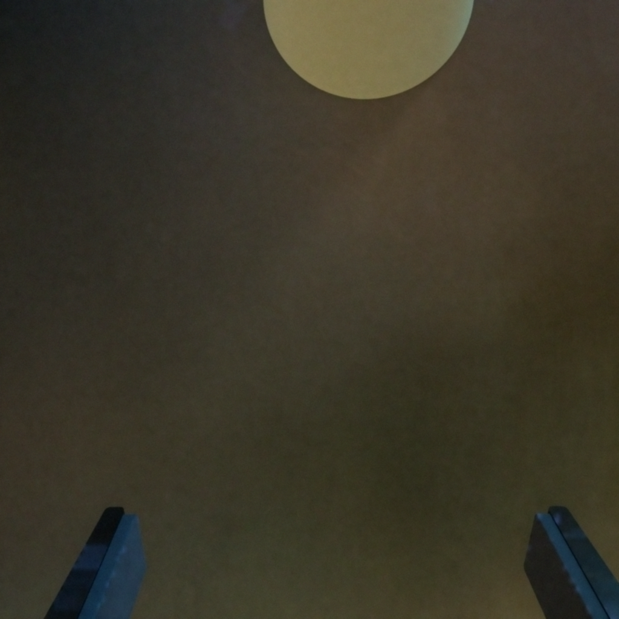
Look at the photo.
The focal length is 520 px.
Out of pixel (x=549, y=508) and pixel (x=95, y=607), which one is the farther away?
pixel (x=549, y=508)
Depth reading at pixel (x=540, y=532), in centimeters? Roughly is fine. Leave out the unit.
11
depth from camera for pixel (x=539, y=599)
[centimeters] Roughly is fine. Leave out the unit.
12
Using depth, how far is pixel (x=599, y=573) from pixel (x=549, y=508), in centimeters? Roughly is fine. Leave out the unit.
2
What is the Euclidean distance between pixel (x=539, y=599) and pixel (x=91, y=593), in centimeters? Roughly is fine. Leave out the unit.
9
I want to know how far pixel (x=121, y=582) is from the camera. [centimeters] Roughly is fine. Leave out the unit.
11
